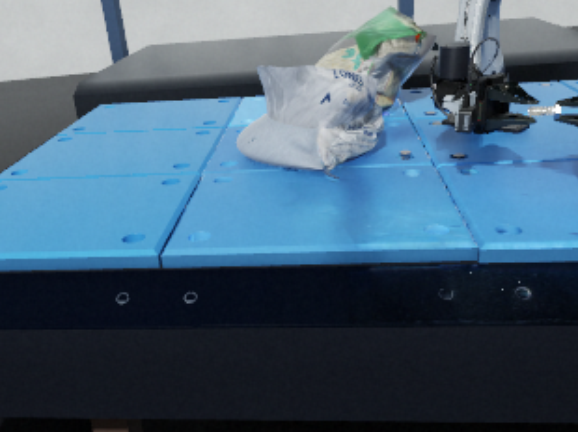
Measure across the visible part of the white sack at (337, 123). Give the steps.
Actual size ≈ 26.0 cm
Edges: (266, 109), (382, 132)
Apparent size = √((382 − 266)² + (132 − 109)²) = 118 px
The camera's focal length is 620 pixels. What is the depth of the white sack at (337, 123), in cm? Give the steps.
Distance from the camera = focal length × actual size / apparent size = 620 × 26.0 / 118 = 136.6 cm
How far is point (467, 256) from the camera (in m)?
0.958
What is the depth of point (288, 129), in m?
1.310
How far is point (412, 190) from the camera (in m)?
1.168
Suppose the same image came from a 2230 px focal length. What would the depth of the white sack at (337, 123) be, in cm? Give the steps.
Distance from the camera = focal length × actual size / apparent size = 2230 × 26.0 / 118 = 491.4 cm
